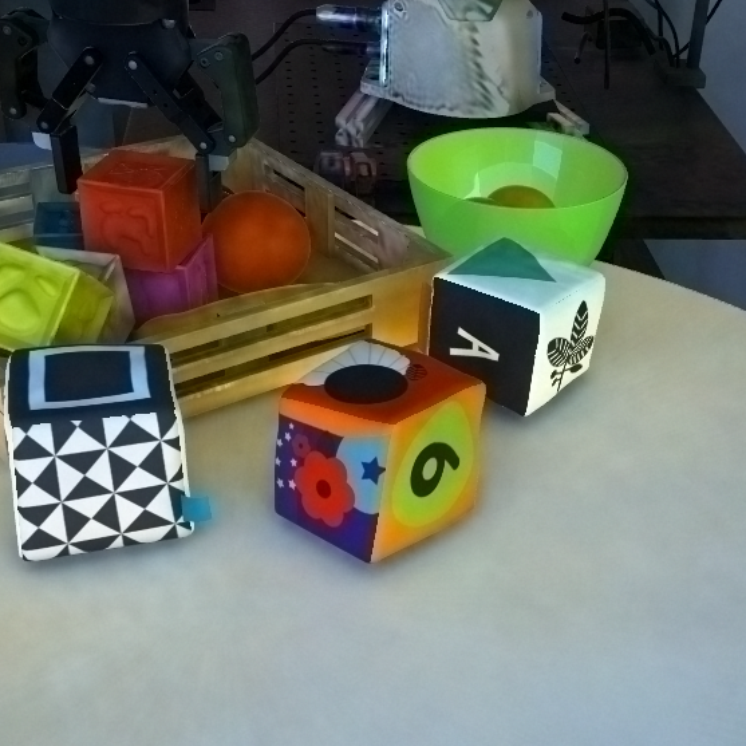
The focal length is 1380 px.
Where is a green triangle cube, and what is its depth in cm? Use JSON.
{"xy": [505, 335], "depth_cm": 79.6}
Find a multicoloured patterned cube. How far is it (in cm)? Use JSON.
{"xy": [385, 426], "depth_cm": 65.6}
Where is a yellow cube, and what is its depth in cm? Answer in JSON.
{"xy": [22, 300], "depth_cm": 73.5}
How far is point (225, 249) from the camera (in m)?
0.889
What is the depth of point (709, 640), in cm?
67.3
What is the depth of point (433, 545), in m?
0.720
